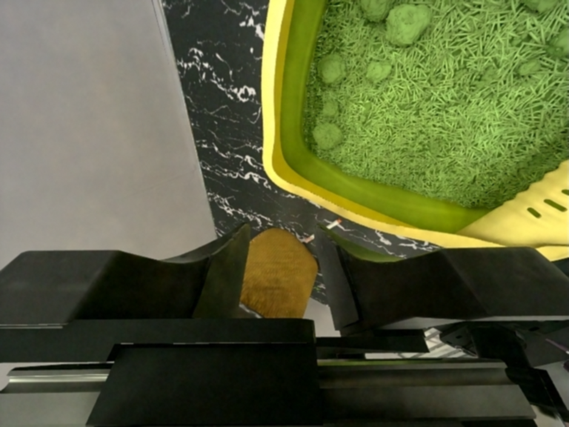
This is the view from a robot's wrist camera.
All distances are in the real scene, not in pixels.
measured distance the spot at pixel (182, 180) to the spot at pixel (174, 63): 265 millimeters
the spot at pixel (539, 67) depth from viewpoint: 157 millimeters
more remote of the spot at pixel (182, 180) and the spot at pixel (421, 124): the spot at pixel (182, 180)
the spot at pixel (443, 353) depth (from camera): 444 millimeters
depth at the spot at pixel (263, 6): 244 millimeters
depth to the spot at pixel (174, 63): 366 millimeters
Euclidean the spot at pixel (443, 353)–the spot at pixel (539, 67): 602 millimeters
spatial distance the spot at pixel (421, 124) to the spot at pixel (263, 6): 275 millimeters
